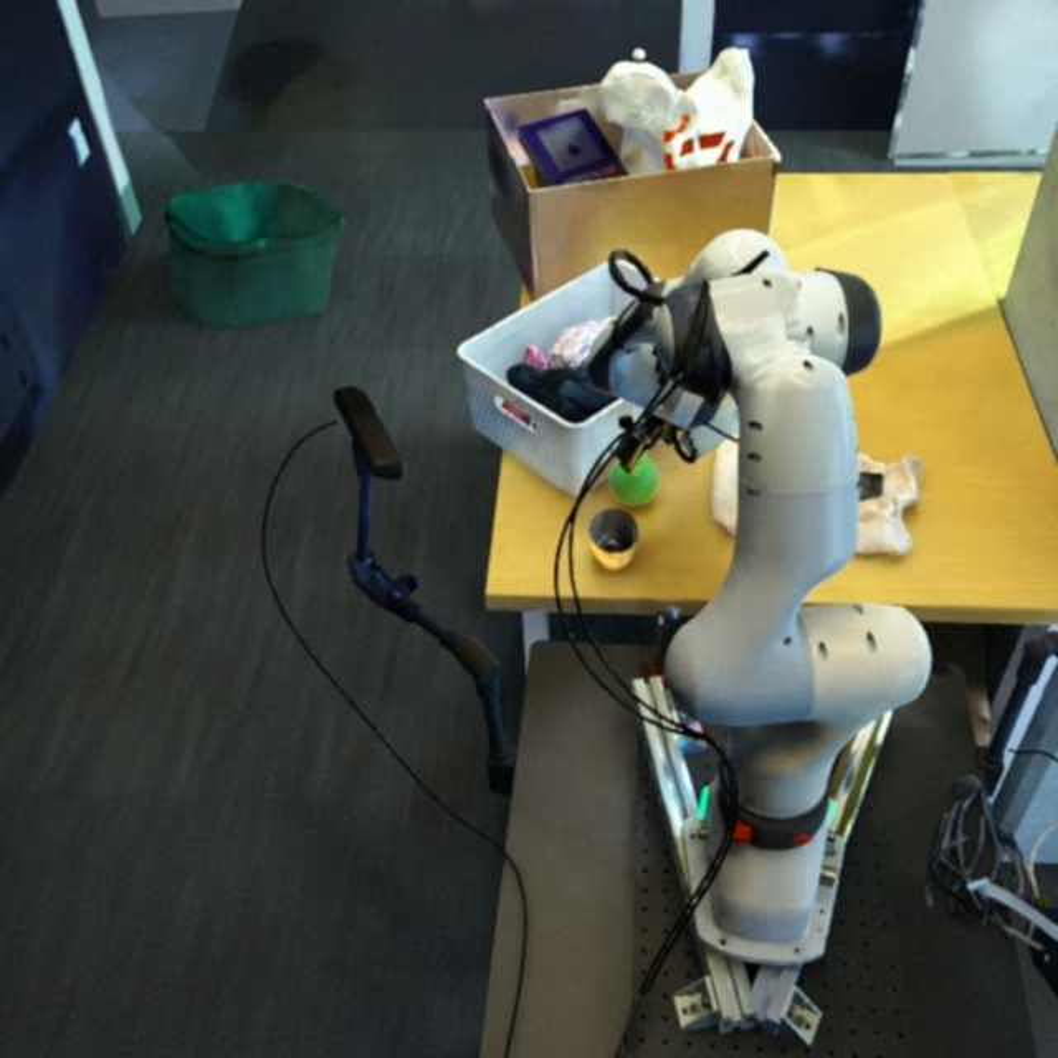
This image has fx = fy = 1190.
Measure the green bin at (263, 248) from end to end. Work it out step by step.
Physical size ≈ 43.9 cm
Edge pixels: (250, 182), (264, 322)
Size in pixels = √((264 − 250)² + (322 − 182)²) = 141 px
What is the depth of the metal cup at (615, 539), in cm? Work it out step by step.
Physical size ≈ 7.3 cm
Edge pixels: (590, 539), (637, 539)
Size in pixels = 637 − 590 = 47 px
Depth = focal length × physical size / size in pixels = 1190 × 7.3 / 47 = 184.8 cm
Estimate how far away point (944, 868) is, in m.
1.431
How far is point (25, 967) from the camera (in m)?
2.157
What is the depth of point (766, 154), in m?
2.190
